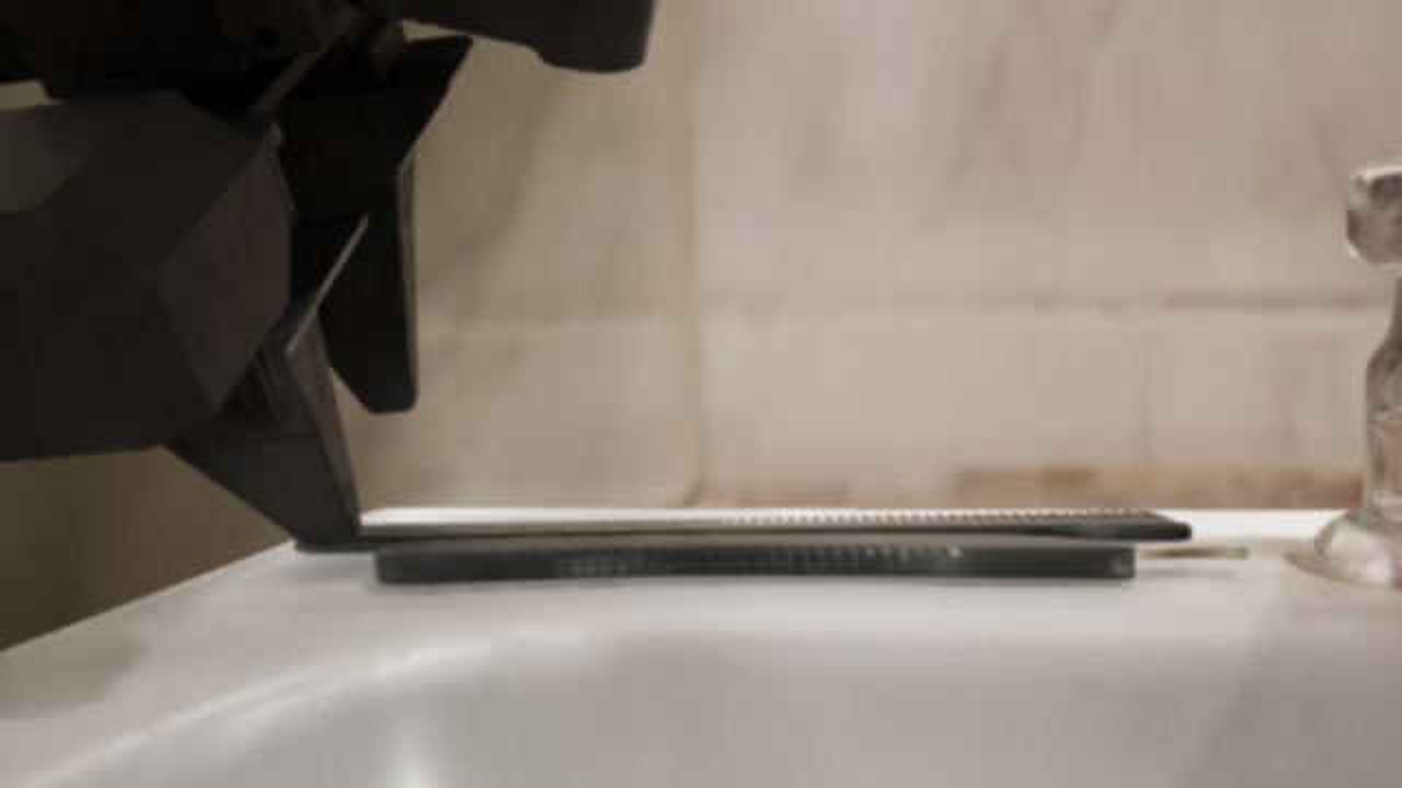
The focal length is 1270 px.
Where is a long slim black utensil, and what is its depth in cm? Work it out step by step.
Location: (1015, 552)
Endpoints: (374, 561), (1250, 553)
Apparent size = √((1250 − 374)² + (561 − 553)²) = 876 px
Physical size ≈ 14.7 cm
Depth = focal length × physical size ÷ apparent size = 1270 × 14.7 ÷ 876 = 21.3 cm
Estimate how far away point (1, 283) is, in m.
0.129
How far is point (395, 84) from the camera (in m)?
0.243
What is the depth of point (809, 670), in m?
0.199
